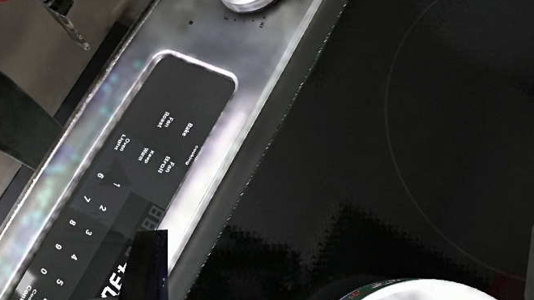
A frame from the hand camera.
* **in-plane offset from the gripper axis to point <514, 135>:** 161 millimetres to the right; 48 millimetres down
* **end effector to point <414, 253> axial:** 213 millimetres
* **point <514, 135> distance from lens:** 426 millimetres
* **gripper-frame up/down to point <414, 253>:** 112 millimetres down
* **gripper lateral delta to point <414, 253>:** 91 millimetres to the right
